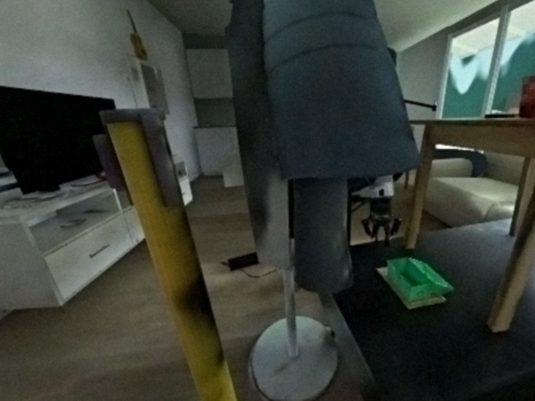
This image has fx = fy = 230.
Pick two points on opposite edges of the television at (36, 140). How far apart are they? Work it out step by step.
Physical span ≈ 64.4 cm
Edges: (30, 193), (43, 90)
Span in the image = √((43 − 30)² + (193 − 90)²) = 104 px
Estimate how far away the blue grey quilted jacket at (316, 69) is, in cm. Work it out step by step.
Physical span ≈ 33.9 cm
Edges: (232, 92), (388, 50)
Span in the image = √((388 − 232)² + (92 − 50)²) = 162 px
Distance from the camera = focal length × physical span ÷ span in the image = 230 × 33.9 ÷ 162 = 48.1 cm
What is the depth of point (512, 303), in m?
0.579
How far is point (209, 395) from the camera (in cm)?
44.0
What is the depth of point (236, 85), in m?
0.504
